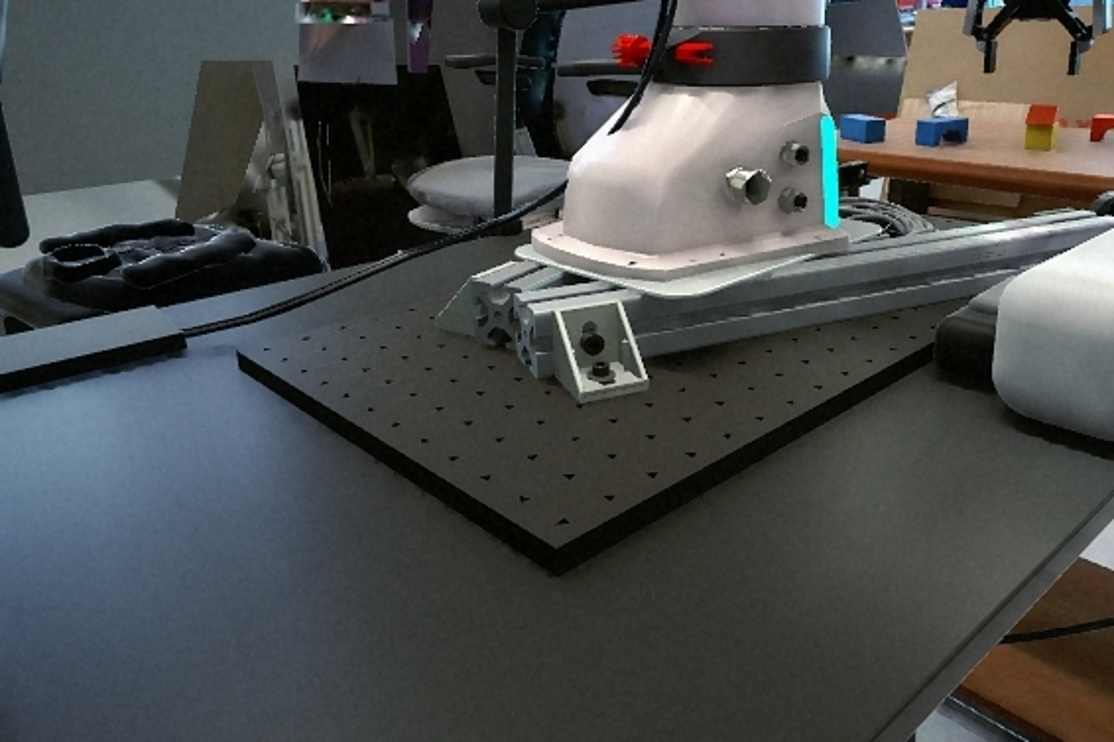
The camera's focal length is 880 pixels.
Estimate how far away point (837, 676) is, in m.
0.28
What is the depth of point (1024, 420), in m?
0.45
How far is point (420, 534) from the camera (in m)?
0.36
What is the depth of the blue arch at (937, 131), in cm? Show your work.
Real size ≈ 6.6 cm
Endpoints: (915, 131), (967, 131)
Size in pixels = 967 - 915 = 52 px
Distance from the camera = focal length × real size / size in pixels = 880 × 6.6 / 52 = 111.7 cm
